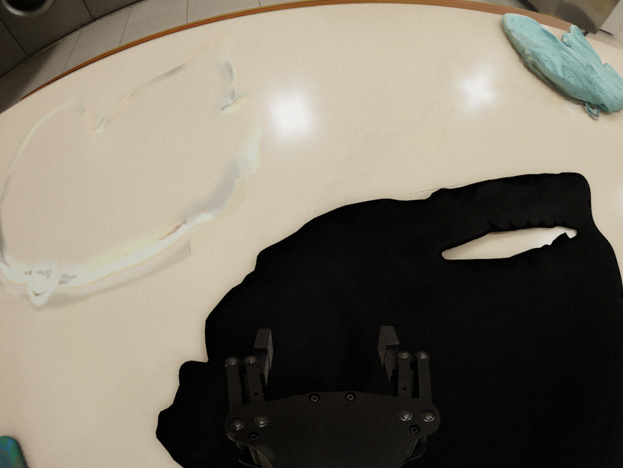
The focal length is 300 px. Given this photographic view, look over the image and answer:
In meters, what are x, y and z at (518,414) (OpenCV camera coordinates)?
(0.191, 0.168, 0.201)

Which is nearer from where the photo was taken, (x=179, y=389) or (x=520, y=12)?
(x=179, y=389)

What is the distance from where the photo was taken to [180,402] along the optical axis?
0.679ft

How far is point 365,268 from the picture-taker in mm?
245

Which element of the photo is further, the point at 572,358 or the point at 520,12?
the point at 520,12

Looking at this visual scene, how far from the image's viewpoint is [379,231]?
253mm

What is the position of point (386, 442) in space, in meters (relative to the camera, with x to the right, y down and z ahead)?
(0.029, 0.081, 0.097)

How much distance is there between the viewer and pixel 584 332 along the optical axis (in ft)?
0.73

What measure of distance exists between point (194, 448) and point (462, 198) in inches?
12.87

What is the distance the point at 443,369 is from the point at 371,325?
0.242 feet

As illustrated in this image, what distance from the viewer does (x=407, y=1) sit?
0.76m

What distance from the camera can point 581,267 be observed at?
0.809 ft

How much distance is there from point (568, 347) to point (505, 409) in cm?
10.0

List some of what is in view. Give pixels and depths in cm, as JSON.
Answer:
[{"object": "crumpled mint cloth", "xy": [528, 37], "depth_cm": 34.6}]

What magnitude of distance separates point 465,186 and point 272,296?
0.21 m

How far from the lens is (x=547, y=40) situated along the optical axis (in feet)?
1.17

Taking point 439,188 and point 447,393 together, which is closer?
point 447,393

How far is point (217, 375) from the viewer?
0.21 m
